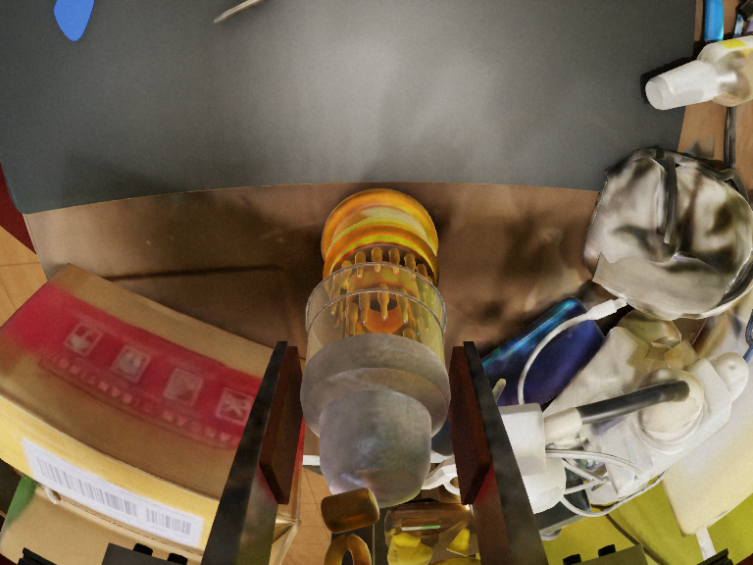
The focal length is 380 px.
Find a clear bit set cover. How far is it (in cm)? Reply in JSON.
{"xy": [376, 407], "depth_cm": 8.9}
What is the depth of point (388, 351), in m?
0.10
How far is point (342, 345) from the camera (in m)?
0.10
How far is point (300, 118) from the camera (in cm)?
15.4
